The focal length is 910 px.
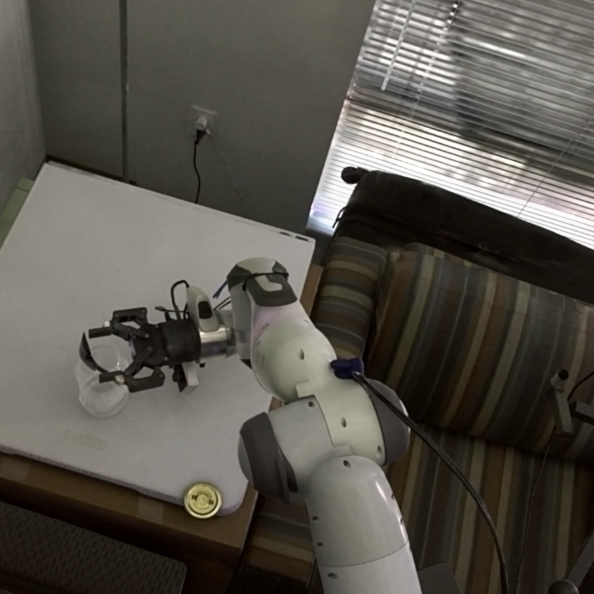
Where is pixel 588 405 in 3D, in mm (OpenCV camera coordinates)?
(434, 162, 1370)

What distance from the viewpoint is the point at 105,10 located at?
80.82 inches

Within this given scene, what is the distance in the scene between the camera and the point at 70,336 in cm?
173.1

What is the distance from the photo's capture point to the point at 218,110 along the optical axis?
224.2 cm

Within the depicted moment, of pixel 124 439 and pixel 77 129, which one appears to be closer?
pixel 124 439

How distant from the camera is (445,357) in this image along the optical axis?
6.199 ft

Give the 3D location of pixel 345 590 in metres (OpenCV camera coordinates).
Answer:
(0.054, 0.329, 1.032)

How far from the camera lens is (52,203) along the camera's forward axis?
1.867m

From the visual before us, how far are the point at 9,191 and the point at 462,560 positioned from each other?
1447 millimetres

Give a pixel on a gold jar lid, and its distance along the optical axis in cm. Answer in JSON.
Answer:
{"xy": [199, 505], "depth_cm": 160.6}

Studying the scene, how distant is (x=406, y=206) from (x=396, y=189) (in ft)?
0.170

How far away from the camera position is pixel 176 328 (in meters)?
1.531

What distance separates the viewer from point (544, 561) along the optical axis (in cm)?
192.1

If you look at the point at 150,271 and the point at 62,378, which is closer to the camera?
the point at 62,378

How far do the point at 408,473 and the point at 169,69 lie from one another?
108.6cm

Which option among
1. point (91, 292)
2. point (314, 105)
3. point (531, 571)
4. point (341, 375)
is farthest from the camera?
point (314, 105)

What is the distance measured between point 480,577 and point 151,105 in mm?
1354

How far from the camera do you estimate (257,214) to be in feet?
8.432
